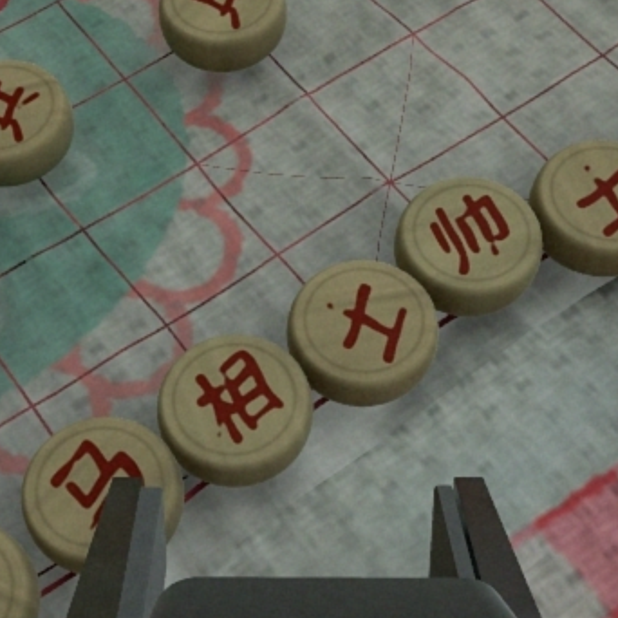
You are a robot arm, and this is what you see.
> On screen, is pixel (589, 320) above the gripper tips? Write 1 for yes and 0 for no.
1.
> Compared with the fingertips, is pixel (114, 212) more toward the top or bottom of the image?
Top.
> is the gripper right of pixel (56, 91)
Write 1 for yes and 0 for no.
1
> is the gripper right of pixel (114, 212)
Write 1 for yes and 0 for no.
1
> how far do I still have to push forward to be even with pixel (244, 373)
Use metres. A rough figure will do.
About 0.05 metres.
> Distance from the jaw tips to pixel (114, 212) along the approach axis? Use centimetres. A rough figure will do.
About 9 centimetres.
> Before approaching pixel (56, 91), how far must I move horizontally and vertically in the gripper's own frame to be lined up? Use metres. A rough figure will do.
Left by 0.05 metres; up by 0.04 metres.
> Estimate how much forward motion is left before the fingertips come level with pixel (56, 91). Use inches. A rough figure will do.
About 4 inches.
